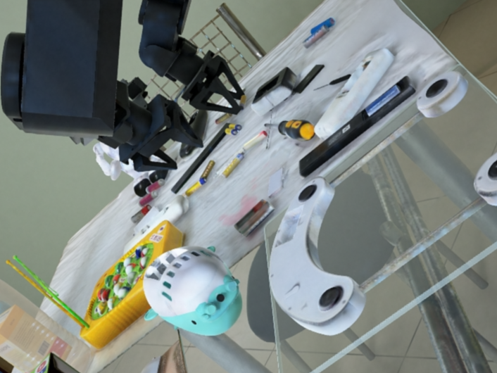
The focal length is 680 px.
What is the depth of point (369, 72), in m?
0.829
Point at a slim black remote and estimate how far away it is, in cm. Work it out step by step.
Pixel: (362, 119)
Edge pixels: (298, 173), (412, 82)
Size in pixels = sqrt((412 - 298)^2 + (173 - 82)^2) = 146 px
True size: about 16.3 cm
Depth = focal length * true size / size in pixels = 680 * 16.3 / 146 = 75.9 cm
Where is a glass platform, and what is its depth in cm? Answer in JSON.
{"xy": [456, 181], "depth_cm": 56.6}
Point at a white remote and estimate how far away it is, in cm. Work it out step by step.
Pixel: (357, 85)
Edge pixels: (321, 139), (386, 48)
Size in pixels = sqrt((386 - 321)^2 + (139 - 48)^2) = 112 px
True size: about 13.9 cm
Depth = focal length * true size / size in pixels = 680 * 13.9 / 112 = 84.4 cm
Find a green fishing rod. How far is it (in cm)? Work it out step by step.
Pixel: (52, 294)
Edge pixels: (14, 255), (88, 327)
Size in pixels = sqrt((88 - 14)^2 + (327 - 255)^2) = 103 px
True size: about 14.7 cm
Depth = focal length * true size / size in pixels = 680 * 14.7 / 103 = 97.0 cm
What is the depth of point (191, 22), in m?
2.850
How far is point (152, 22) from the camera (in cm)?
115.4
